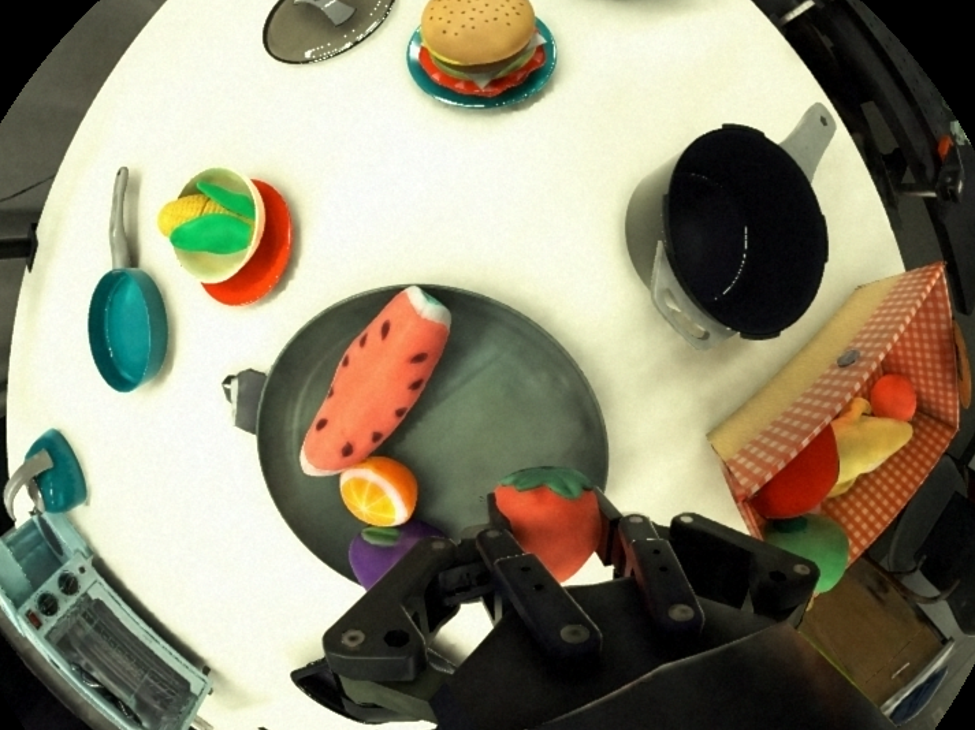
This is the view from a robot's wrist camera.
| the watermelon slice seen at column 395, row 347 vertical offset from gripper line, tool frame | 7cm up |
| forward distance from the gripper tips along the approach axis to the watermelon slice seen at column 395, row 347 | 4cm |
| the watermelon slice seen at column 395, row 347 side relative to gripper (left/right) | left |
